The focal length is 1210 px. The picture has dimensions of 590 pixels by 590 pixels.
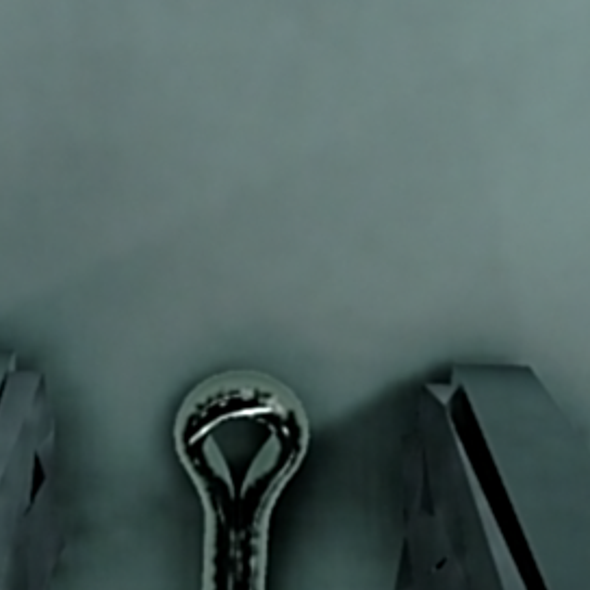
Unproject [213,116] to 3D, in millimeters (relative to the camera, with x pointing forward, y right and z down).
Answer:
(66, -4, -10)

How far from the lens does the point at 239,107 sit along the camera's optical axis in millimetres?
66

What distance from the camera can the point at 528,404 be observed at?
6.7 cm

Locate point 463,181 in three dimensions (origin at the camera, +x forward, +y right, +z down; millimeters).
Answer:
(68, 9, -6)

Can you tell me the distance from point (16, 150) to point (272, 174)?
0.047ft

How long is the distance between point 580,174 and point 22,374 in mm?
33

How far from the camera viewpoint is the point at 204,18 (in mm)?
63

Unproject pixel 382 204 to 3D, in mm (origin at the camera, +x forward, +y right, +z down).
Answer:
(68, 5, -5)

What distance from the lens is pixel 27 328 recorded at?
0.070 meters

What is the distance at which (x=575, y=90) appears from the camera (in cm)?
6.6

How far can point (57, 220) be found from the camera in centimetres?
6.8

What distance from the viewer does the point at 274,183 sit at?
0.221 feet

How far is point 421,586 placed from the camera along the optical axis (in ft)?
0.217

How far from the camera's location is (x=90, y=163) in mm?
66
